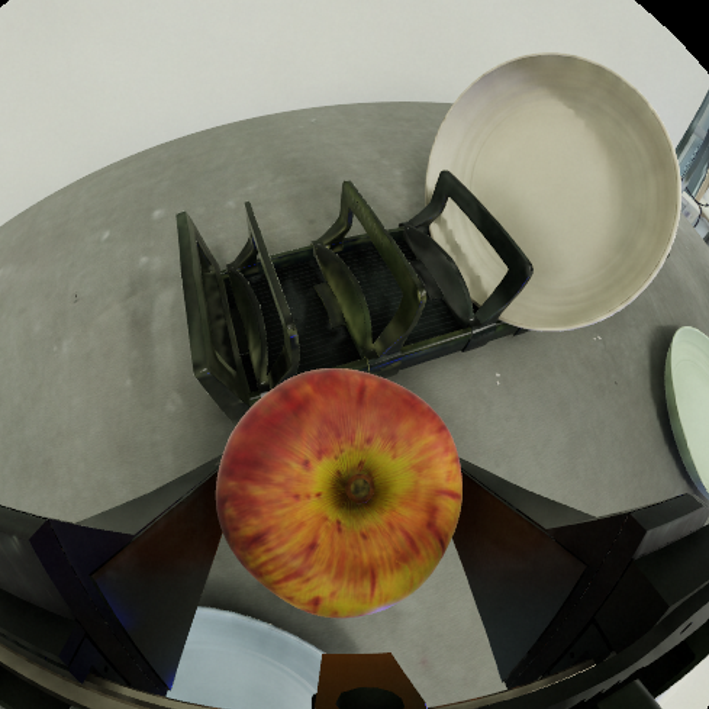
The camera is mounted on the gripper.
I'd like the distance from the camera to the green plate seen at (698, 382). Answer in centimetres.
25.1 centimetres or so.
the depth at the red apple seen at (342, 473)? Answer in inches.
3.2 inches, roughly.
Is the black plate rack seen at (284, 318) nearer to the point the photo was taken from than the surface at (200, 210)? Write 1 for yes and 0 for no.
1
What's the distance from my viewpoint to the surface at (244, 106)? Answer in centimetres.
About 39.5 centimetres.
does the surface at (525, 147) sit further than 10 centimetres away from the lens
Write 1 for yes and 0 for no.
1
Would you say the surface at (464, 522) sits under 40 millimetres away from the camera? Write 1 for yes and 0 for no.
0
